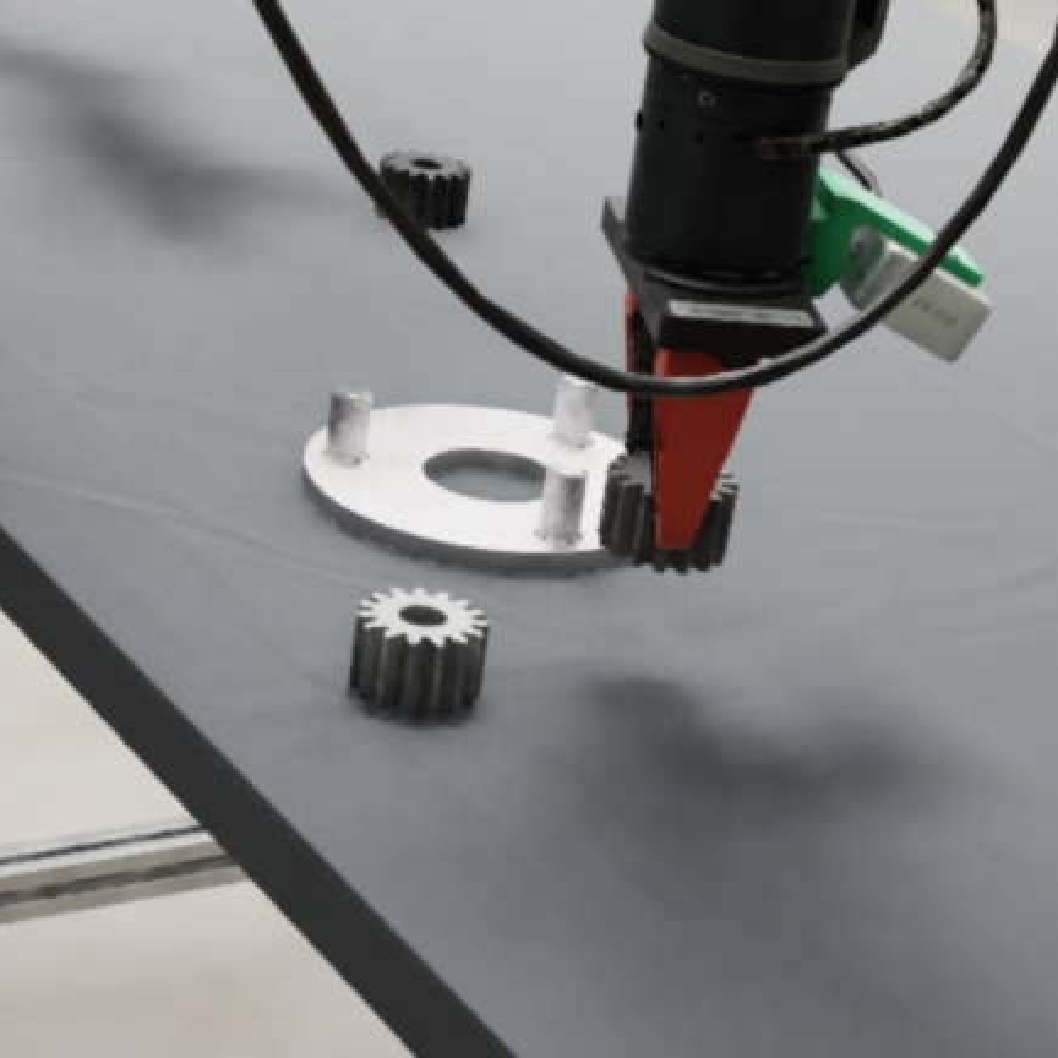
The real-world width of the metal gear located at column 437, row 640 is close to 42 mm.
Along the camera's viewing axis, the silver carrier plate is 1100 mm out.
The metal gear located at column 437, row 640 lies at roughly 963 mm from the camera.
